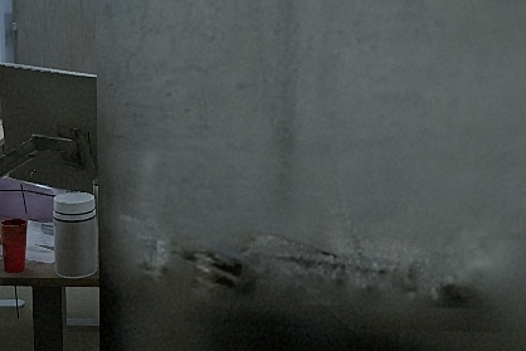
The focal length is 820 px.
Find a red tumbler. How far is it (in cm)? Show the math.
Location: (18, 228)
Edges: (13, 219), (13, 272)
Span in pixels = 272 − 219 = 53 px
True span ≈ 14.3 cm
Depth = focal length × true span ÷ span in pixels = 820 × 14.3 ÷ 53 = 221.2 cm
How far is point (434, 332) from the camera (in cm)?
219.3
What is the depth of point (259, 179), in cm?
209.3
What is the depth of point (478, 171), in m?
2.101
